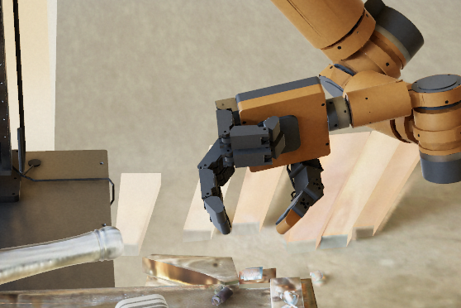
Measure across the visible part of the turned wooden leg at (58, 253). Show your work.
Real size ≈ 3.9 cm
Endpoints: (56, 240), (62, 267)
Size in pixels = √((62 − 56)² + (267 − 240)²) = 28 px
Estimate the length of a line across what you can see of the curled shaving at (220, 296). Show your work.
Real size ≈ 3.3 cm
Endpoints: (212, 304), (230, 289)
Size in pixels = √((230 − 212)² + (304 − 289)²) = 23 px
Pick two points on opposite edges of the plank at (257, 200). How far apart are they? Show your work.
Real size ≈ 8.4 cm
Endpoints: (240, 194), (269, 204)
Size in pixels = √((269 − 240)² + (204 − 194)²) = 31 px
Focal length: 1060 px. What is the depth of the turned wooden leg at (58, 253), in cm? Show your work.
Distance from the camera = focal length × real size / size in pixels = 1060 × 3.9 / 28 = 147.6 cm
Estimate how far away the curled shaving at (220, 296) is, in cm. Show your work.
Distance from the camera = focal length × real size / size in pixels = 1060 × 3.3 / 23 = 152.1 cm
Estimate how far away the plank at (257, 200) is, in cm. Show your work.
Distance from the camera = focal length × real size / size in pixels = 1060 × 8.4 / 31 = 287.2 cm
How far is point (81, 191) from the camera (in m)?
2.20
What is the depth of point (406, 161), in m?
3.13
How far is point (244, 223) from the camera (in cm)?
279.4
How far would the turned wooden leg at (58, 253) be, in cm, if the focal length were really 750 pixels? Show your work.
Distance from the camera = focal length × real size / size in pixels = 750 × 3.9 / 28 = 104.5 cm
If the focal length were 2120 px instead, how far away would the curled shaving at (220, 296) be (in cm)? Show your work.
Distance from the camera = focal length × real size / size in pixels = 2120 × 3.3 / 23 = 304.2 cm
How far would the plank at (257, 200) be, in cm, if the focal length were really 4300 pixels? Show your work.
Distance from the camera = focal length × real size / size in pixels = 4300 × 8.4 / 31 = 1165.2 cm
